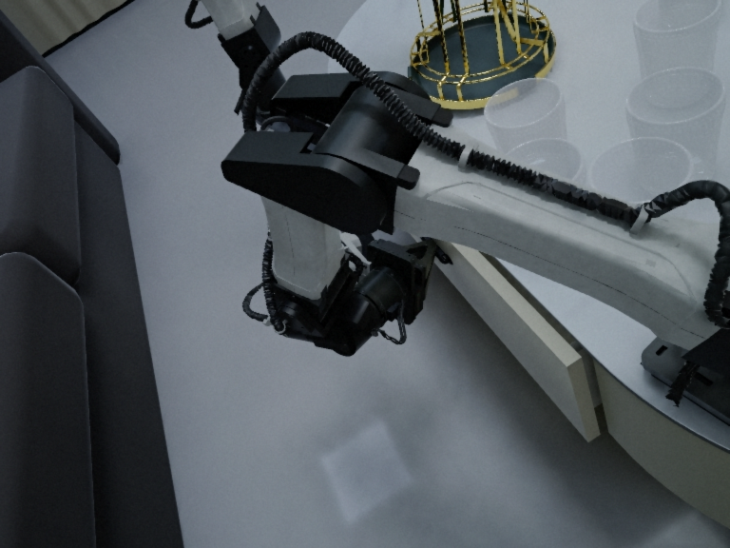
depth check: pixel column 688, row 283 beyond the cup rack @ column 455, row 68?
[A] No
[B] Yes

A

Is pixel column 423, row 428 nearer the camera than pixel column 681, row 327 is?
[A] No
[B] Yes

A

From where the camera stands, is pixel column 80, row 458 or pixel column 647, row 224 closer?
[A] pixel column 80, row 458
[B] pixel column 647, row 224

B

I need the actual distance from pixel column 188, row 103 to the cup rack @ column 455, row 68, not the on-screen one.
[A] 1.531 metres
[B] 2.797 metres

A

